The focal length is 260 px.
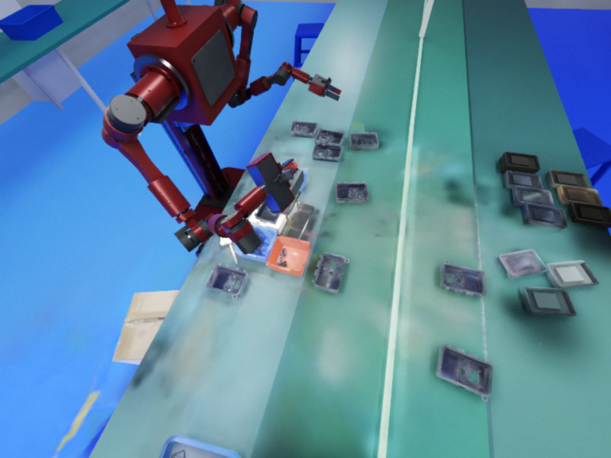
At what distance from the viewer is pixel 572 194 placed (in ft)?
3.473

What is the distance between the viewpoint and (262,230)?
1043 millimetres

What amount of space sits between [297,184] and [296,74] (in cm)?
73.7

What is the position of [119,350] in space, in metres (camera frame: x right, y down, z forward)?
(-0.906, 0.592, 1.273)

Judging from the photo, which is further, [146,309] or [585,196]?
[146,309]

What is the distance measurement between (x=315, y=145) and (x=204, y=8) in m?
0.667

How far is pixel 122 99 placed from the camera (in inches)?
27.51

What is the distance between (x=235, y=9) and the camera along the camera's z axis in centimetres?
109.3

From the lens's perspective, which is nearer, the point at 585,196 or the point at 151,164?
the point at 151,164

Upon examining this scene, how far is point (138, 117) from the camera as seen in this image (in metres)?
0.718

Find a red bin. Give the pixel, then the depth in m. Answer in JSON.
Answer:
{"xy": [300, 248], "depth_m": 1.026}

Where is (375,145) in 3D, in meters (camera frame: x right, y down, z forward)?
(0.342, -0.412, 1.282)

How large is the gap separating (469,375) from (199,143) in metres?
1.519

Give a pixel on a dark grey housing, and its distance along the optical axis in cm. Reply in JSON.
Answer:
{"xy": [342, 188], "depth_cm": 118.5}

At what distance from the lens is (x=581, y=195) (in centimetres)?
105.4

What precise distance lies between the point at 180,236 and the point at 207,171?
755 millimetres

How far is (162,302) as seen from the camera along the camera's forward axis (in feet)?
4.548

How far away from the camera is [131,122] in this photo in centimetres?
70.3

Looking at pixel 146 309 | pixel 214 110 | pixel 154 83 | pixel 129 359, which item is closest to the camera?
pixel 154 83
